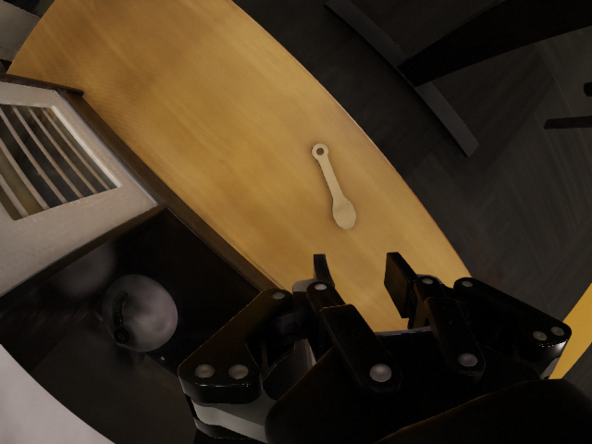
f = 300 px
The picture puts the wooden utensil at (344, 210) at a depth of 50.9 cm.
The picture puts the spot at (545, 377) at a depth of 7.4 cm.
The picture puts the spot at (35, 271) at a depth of 16.2 cm.
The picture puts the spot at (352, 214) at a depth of 51.3 cm.
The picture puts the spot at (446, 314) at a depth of 8.8 cm.
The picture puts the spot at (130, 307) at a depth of 36.7 cm.
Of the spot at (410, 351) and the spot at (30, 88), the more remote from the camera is the spot at (30, 88).
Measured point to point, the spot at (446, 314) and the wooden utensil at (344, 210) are 42.5 cm apart.
